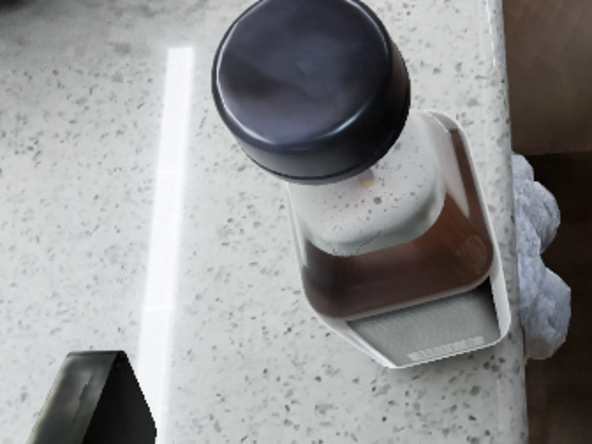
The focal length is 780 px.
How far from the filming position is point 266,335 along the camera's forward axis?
377mm

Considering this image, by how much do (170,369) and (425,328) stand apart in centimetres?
15.6

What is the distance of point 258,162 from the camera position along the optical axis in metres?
0.17

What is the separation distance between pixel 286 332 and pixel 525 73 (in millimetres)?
642

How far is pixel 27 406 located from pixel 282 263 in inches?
5.39

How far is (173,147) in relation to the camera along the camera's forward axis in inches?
16.65

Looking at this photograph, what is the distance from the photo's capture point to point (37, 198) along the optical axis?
1.430ft

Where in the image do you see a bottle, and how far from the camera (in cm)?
(379, 286), 23.2 cm

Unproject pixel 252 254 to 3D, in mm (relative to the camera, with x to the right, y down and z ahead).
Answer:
(-20, 16, 392)

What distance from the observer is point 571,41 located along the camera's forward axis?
2.725 feet

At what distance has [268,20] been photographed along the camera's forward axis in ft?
0.55

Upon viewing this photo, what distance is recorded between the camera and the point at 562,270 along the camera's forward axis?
117.9 cm

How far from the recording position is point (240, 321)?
383mm

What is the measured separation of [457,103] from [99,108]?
7.54 inches

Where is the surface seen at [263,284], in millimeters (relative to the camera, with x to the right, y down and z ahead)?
(-14, 30, 385)
